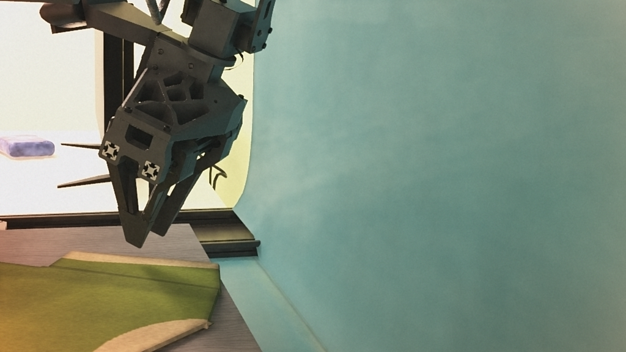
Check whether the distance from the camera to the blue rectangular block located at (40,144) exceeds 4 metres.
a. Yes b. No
b
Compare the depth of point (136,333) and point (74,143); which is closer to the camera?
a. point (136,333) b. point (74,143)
a
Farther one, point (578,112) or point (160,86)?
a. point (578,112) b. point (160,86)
b
